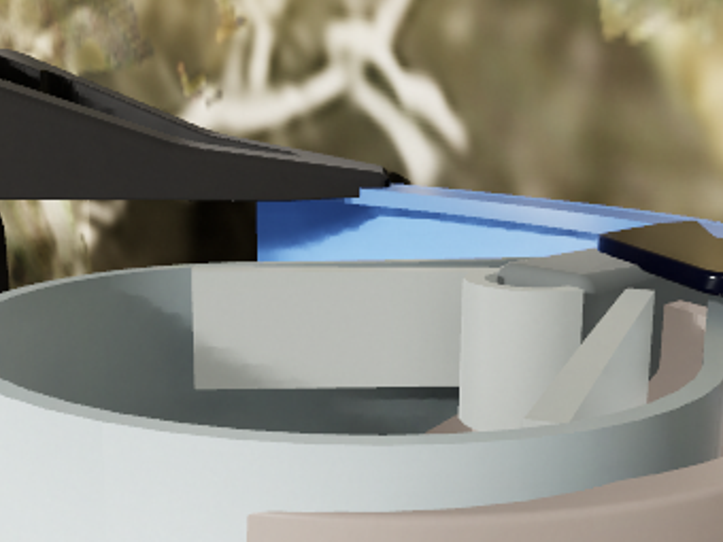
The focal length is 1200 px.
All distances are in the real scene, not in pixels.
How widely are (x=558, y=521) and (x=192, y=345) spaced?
0.07 metres

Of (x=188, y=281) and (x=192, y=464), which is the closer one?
(x=192, y=464)

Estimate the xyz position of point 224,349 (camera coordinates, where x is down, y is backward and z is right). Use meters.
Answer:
(0.009, -0.137, -0.016)

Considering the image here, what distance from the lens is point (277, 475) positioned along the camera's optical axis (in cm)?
7.5

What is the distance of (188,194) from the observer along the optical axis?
0.595ft

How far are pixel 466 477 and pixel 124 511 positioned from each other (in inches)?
0.90

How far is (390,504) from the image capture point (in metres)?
0.08

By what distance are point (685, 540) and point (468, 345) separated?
0.05 metres

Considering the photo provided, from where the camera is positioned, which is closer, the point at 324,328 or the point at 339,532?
the point at 339,532

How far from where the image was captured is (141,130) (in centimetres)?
18.0

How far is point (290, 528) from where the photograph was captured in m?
0.08

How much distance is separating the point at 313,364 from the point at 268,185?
0.05m

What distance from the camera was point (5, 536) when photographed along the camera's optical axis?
87 mm

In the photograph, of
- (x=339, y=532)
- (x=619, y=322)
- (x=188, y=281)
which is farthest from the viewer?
(x=188, y=281)

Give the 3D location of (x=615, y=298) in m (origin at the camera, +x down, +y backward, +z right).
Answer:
(0.003, -0.130, 0.028)

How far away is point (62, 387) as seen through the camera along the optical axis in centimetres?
12.7

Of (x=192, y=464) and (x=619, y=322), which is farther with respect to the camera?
(x=619, y=322)

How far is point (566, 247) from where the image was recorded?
178mm

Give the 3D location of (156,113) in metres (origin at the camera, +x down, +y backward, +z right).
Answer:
(-0.027, -0.211, -0.035)

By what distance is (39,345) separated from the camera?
0.12m

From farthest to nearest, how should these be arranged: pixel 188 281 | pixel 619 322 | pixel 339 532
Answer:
1. pixel 188 281
2. pixel 619 322
3. pixel 339 532
